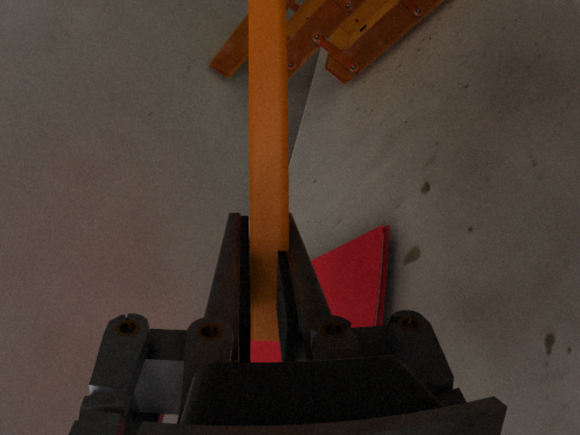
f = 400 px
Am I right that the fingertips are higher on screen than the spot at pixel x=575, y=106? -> No.
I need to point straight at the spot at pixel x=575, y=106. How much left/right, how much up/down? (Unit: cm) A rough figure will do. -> Right by 27 cm, then up by 5 cm.
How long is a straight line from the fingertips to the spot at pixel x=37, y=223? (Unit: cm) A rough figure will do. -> 40 cm.
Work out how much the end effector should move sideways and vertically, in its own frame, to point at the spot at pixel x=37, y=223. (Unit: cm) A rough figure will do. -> Left by 26 cm, then down by 14 cm.
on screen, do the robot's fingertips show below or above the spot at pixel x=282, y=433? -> Above.
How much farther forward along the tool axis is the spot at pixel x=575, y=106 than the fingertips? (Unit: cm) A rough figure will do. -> 12 cm.
